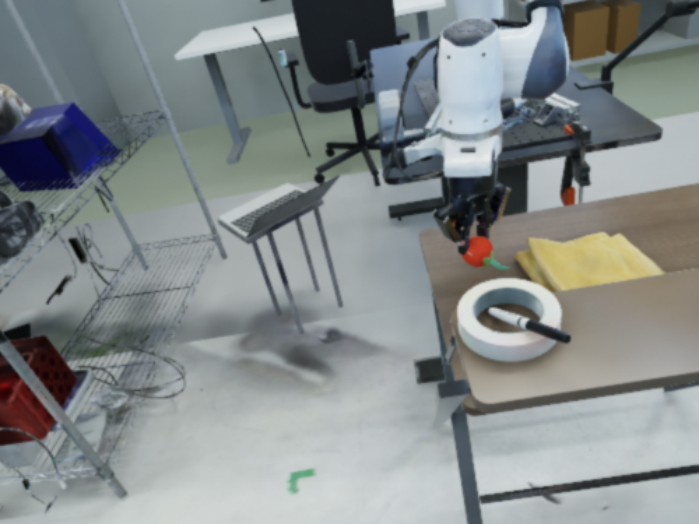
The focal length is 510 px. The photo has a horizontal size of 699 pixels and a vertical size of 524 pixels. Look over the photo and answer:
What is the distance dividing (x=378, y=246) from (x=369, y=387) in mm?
810

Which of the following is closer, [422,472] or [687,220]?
[687,220]

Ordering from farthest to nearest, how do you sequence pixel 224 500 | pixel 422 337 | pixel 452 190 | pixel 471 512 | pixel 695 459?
pixel 422 337 → pixel 224 500 → pixel 695 459 → pixel 471 512 → pixel 452 190

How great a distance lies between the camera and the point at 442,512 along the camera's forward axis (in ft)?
4.167

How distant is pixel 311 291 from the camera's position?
212.3cm

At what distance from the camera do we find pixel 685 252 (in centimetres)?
81.8

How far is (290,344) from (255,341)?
146 mm

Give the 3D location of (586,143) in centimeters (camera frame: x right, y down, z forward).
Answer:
(48.1, -24.0, 101.2)

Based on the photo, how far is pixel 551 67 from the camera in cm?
68.5

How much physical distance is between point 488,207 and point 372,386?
98.3cm

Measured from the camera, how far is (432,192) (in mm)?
2607

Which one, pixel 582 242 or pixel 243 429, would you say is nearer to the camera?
pixel 582 242

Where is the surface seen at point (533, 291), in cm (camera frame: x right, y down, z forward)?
(21.5, 3.4, 58.5)

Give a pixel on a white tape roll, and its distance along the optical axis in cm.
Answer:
(550,306), 56.0 cm

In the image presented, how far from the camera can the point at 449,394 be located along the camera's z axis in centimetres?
52.6

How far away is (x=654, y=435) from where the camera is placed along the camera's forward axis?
1313mm

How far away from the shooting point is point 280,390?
171.1 cm

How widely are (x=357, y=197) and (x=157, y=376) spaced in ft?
4.422
